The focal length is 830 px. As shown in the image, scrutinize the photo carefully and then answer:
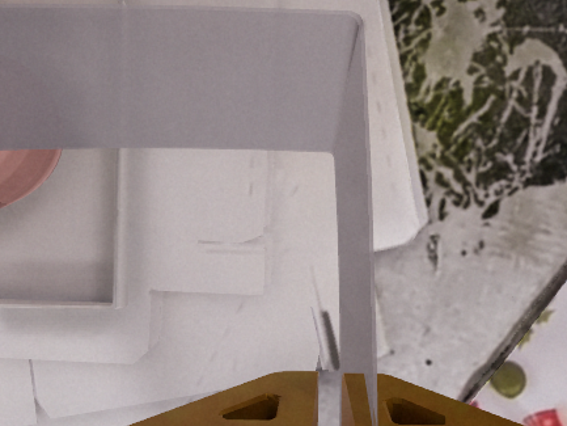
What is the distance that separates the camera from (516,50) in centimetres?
29.4

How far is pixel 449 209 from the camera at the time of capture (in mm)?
293

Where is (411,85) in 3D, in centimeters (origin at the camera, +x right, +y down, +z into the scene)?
(4.6, -4.5, 29.6)

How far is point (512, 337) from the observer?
0.291 metres

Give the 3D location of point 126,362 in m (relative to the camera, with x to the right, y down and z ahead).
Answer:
(-0.054, 0.051, 0.286)

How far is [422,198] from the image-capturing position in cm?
29.4

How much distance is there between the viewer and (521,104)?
0.294 meters

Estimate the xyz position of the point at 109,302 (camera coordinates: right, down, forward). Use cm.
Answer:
(-6.0, 3.1, 28.6)

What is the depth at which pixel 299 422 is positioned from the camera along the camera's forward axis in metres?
0.077

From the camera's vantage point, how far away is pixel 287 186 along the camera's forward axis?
0.944 feet

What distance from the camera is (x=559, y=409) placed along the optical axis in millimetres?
284

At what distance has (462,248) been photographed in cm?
29.3
